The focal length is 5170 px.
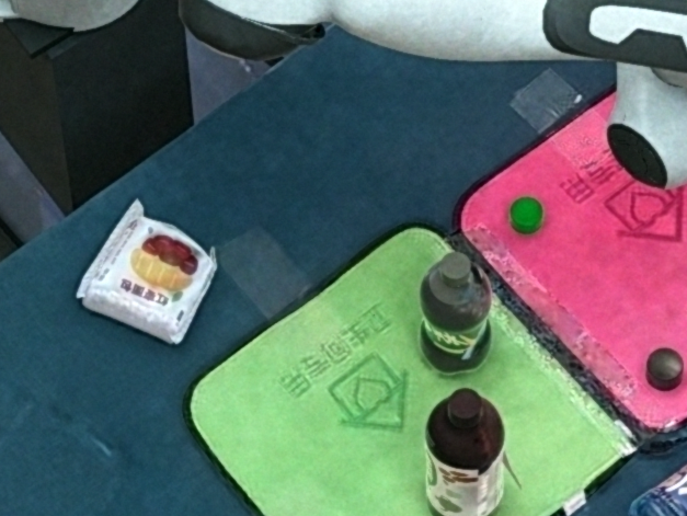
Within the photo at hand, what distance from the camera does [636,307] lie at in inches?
177.55

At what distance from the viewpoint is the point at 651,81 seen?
4333mm

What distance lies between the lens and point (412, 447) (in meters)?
4.452

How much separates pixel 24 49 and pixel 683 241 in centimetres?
61.8

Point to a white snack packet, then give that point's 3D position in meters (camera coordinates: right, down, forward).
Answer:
(146, 279), at (-0.172, 0.019, 4.504)

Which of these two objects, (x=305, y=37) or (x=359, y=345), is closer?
(x=305, y=37)

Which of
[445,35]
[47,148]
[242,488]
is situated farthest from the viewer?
[47,148]

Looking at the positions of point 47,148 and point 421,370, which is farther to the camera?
point 47,148

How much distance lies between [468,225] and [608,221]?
0.405ft

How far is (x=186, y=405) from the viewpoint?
447.4 cm

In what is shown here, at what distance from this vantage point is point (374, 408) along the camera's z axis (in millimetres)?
4470

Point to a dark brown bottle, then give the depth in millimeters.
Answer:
[455,489], 4336 millimeters

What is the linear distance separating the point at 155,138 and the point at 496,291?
50.5 centimetres

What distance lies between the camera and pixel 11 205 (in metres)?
5.123

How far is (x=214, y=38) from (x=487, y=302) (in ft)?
1.275

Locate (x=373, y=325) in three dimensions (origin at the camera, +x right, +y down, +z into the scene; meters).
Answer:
(0.026, 0.059, 4.507)

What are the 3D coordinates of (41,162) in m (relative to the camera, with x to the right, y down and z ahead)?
(-0.287, -0.090, 4.907)

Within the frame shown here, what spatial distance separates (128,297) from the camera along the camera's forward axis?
4.500m

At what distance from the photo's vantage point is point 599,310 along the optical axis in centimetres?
450.9
